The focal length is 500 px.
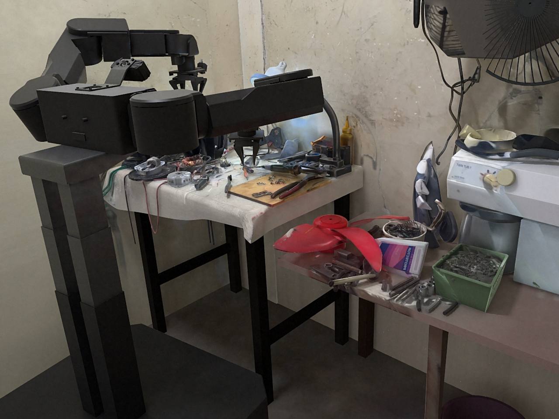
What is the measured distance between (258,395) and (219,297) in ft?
3.087

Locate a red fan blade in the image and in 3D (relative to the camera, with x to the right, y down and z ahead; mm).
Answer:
(310, 236), at (83, 72, 1344)

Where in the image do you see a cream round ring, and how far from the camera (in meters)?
(503,144), 1.135 meters

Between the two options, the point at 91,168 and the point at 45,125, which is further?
the point at 45,125

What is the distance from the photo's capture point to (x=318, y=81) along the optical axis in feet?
3.864

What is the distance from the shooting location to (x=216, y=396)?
1.308 metres

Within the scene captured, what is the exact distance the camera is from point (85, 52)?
143.5 cm

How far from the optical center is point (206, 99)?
3.293 ft

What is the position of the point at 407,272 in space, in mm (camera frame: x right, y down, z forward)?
(316, 156, 1248)

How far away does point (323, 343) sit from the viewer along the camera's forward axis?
1.880 meters

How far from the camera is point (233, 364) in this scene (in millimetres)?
1424

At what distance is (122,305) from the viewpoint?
1.143 m

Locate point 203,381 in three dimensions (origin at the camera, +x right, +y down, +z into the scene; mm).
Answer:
(-206, 466, 1363)

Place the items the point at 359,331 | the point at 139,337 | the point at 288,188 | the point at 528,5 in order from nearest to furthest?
the point at 528,5
the point at 288,188
the point at 139,337
the point at 359,331

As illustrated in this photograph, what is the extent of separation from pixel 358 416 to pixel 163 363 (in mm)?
613

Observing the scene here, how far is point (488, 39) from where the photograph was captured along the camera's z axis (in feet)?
3.554

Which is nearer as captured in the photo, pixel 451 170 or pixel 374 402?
pixel 451 170

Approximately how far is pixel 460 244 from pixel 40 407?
3.753 feet

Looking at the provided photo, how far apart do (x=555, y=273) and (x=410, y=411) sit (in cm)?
66.8

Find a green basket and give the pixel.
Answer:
(457,293)
